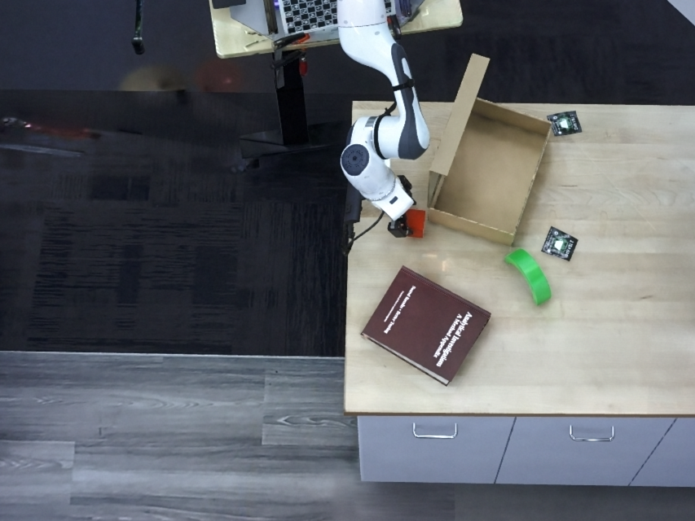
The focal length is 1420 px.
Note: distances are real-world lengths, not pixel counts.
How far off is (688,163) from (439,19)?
2.534ft

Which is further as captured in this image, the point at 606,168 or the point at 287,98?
the point at 287,98

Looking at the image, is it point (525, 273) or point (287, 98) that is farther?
point (287, 98)

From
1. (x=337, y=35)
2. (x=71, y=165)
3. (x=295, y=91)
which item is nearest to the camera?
(x=337, y=35)

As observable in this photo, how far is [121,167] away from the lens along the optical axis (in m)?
4.507

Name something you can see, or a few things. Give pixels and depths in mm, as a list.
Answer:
- dark red book [415, 321]: 3330 mm
- brown cardboard box [508, 139]: 3536 mm
- green arch block [532, 275]: 3333 mm
- dark tea packet [567, 246]: 3429 mm

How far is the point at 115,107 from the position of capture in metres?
4.587

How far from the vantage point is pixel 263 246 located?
439.6cm

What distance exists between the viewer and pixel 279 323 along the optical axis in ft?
14.111

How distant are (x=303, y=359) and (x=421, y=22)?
1.098m

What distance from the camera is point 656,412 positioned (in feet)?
10.741

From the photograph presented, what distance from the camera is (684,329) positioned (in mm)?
3348

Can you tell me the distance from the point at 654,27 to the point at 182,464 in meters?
2.087

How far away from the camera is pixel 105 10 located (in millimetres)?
4724

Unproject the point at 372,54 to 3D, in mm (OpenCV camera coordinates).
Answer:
(56, -452, 3118)

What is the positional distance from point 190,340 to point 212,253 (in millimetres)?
289

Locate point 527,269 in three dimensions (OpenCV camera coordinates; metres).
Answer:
(0.425, 0.022, 3.336)

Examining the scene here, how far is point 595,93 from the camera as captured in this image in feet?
15.000
